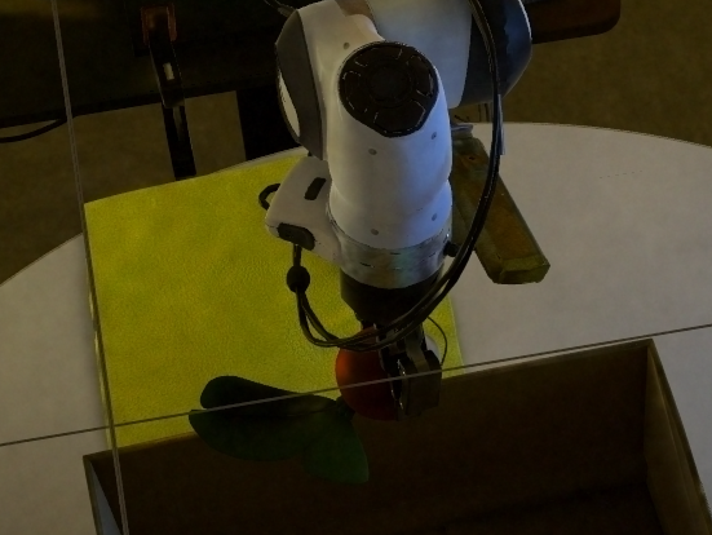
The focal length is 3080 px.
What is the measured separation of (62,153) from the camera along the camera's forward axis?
370.2 centimetres

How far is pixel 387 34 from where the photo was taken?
214.7 centimetres

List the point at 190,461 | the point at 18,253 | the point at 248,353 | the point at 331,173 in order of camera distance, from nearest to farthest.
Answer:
the point at 331,173 < the point at 190,461 < the point at 248,353 < the point at 18,253

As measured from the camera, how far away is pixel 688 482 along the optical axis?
2384 mm

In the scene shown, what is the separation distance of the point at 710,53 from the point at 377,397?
4.957ft

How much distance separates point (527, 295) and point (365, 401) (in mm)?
457

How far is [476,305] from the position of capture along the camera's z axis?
2.741 meters

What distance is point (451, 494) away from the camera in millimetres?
2579

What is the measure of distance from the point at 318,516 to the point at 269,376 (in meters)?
0.210

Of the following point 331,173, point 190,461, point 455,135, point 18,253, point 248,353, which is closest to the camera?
point 331,173

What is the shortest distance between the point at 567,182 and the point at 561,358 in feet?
1.346

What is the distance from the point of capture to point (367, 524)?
2594mm

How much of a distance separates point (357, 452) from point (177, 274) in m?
0.483

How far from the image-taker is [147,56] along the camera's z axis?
2.871m

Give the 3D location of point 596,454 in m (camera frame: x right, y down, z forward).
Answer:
(0.199, 0.155, 2.549)

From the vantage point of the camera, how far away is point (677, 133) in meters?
3.668

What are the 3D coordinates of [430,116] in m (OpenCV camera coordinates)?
(0.050, -0.101, 2.073)

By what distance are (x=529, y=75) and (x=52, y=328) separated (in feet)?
3.670

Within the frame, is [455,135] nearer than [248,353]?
Yes

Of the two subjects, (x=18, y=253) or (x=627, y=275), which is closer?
(x=627, y=275)

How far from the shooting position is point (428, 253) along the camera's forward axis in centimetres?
217.3

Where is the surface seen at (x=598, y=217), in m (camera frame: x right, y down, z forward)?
(0.219, -0.045, 2.779)

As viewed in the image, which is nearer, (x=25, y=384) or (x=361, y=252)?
(x=361, y=252)
